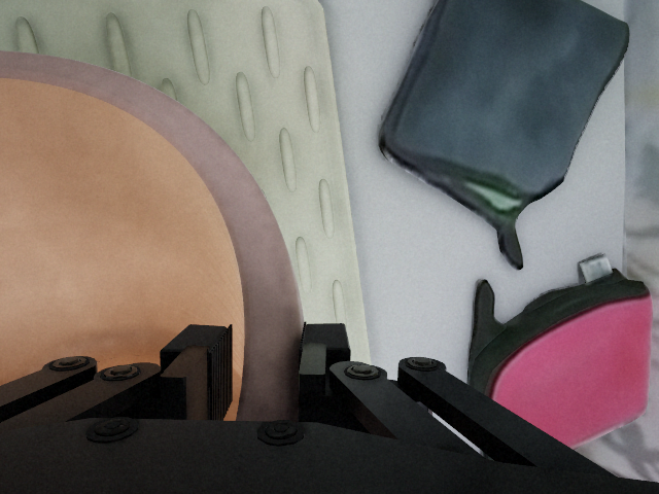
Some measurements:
Work out how far the point at 334,241 is from the point at 31,16. I need it in cm. Return JSON.
=> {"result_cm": 19.7}
What's the distance to the point at 444,238 from the camera position (cm)? Return JSON.
=> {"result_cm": 33.8}
I'm trying to figure out if the point at 202,228 or the point at 31,16 is closer to the camera. Which? Return JSON.
=> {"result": "point at 202,228"}
Estimate how far from the lens the point at 334,241 is. I need it in cm. Return JSON.
=> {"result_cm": 30.4}
distance camera the point at 315,295
I need it in cm. Return JSON.
=> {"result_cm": 30.7}
What is the depth value of the point at 556,407 (cm)? Return JSON.
=> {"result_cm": 36.6}
